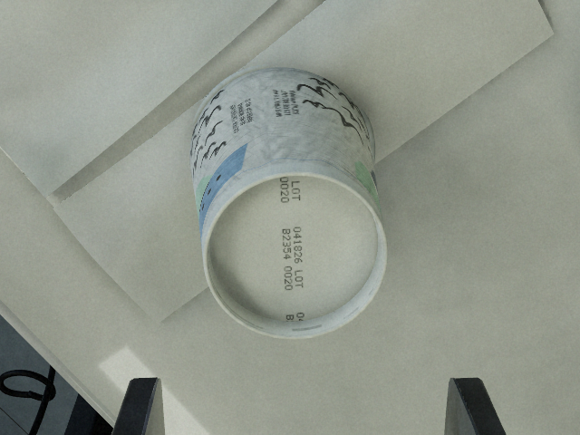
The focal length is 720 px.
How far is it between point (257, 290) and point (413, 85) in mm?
134

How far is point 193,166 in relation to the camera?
0.305 metres

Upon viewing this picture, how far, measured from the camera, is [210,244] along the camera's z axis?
0.239m

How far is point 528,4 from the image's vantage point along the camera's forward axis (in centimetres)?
31.8

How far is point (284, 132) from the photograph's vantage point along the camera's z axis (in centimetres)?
25.2

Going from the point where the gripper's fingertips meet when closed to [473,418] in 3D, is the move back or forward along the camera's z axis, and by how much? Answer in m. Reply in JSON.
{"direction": "back", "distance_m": 0.023}

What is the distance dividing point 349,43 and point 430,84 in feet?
0.141

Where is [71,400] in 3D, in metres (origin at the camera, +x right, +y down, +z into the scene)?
(-0.427, 0.356, 1.397)

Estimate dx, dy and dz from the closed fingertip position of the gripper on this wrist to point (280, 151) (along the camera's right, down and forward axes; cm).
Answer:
(-0.6, -6.4, 7.2)

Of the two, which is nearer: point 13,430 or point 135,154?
point 135,154

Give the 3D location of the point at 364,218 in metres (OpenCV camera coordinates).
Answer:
(0.025, 0.000, 0.239)

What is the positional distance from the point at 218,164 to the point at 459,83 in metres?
0.133

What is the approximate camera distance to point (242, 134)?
0.262 metres

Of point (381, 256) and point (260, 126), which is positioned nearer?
point (381, 256)

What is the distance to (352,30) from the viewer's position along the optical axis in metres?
0.315

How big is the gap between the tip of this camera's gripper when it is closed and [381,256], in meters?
0.083

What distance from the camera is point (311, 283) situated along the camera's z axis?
0.248 metres

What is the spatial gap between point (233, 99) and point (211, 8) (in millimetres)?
44

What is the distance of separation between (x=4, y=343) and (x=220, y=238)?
48.84 inches

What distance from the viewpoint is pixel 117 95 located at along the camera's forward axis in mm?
323

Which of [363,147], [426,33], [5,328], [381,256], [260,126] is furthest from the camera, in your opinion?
[5,328]

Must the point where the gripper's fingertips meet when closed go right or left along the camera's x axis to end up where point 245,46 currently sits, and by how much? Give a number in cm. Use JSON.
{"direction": "left", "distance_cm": 2.3}

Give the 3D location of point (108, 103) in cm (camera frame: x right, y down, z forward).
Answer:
(-8.2, -5.1, 32.4)

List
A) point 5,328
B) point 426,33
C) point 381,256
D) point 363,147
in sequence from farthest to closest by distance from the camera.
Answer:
point 5,328, point 426,33, point 363,147, point 381,256

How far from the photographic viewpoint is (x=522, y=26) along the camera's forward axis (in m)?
0.322
